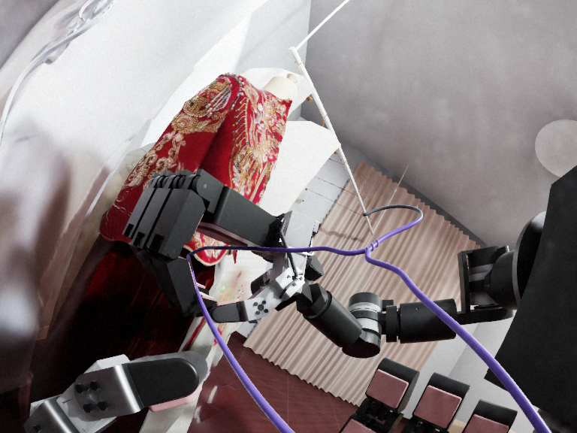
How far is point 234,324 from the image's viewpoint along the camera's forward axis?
102.2cm

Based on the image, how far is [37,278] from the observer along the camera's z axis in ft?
1.795

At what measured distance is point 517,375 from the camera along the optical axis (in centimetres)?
18.7

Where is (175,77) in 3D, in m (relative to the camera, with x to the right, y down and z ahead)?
(-0.362, -0.446, 0.715)

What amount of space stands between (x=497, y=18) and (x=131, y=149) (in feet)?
6.826

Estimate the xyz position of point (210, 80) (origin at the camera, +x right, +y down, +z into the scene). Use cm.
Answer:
(-43.0, -75.0, 129.3)

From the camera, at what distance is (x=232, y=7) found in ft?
2.292

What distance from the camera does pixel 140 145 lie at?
3.633ft

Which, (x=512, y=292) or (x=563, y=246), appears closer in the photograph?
(x=563, y=246)

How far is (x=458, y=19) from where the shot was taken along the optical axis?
41.34 inches

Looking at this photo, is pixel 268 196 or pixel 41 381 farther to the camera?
pixel 268 196

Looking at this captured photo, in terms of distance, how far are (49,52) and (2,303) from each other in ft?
2.272

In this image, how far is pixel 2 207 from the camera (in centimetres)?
35.8

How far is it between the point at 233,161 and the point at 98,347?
53.7 cm

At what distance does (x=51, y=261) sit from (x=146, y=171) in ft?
1.718

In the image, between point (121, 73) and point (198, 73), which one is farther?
point (198, 73)

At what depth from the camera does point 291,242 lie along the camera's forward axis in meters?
0.281

